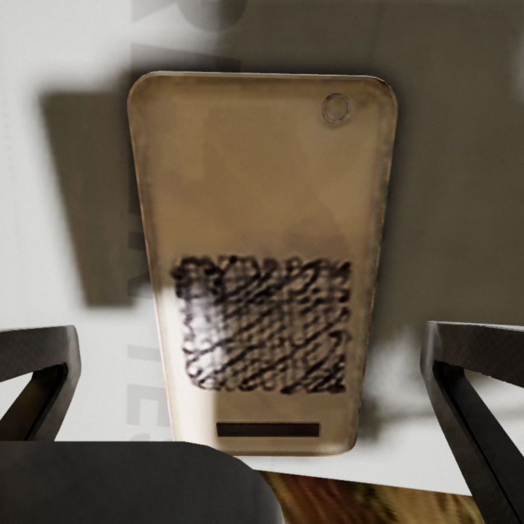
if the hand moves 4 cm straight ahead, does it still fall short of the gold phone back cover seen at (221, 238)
no
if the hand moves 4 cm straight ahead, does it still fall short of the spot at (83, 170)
no
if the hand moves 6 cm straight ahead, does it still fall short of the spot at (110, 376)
no
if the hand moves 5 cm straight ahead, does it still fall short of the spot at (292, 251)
no
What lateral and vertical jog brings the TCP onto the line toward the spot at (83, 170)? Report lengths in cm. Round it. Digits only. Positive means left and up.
(5, 5)
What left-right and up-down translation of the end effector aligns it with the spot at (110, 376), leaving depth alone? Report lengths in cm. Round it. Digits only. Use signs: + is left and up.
(5, -3)
